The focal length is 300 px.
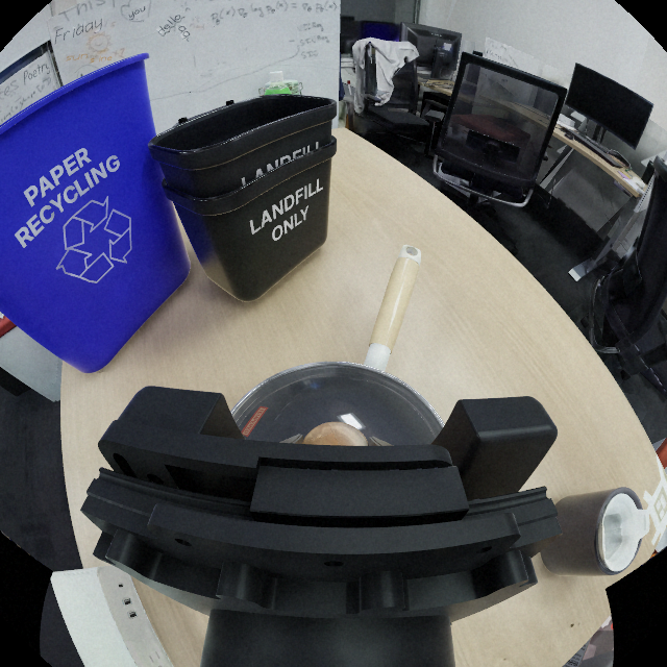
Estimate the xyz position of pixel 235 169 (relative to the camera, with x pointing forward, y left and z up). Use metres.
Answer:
(0.216, 0.082, 0.137)

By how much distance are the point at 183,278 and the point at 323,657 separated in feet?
1.43

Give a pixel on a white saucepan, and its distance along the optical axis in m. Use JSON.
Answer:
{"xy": [389, 324], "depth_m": 0.256}

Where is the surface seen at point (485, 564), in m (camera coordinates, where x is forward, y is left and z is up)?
(0.033, -0.024, -0.036)

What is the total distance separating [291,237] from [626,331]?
1.12 metres

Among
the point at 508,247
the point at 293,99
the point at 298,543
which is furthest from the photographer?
the point at 508,247

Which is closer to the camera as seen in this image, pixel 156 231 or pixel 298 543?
pixel 298 543

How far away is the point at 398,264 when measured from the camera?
288 mm

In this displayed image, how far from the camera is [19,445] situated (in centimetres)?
84.5

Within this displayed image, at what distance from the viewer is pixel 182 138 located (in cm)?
24.9

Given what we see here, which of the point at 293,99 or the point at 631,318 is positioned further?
the point at 631,318

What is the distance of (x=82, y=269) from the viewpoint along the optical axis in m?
0.23

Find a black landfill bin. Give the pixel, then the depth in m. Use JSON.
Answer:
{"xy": [254, 223], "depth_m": 0.274}

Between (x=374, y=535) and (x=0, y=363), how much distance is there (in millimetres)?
1458

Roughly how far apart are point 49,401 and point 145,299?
1.41 meters

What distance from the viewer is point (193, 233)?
293 mm

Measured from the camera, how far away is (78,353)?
0.27 metres

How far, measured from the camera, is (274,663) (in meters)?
0.03

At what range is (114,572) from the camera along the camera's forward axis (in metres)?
0.16
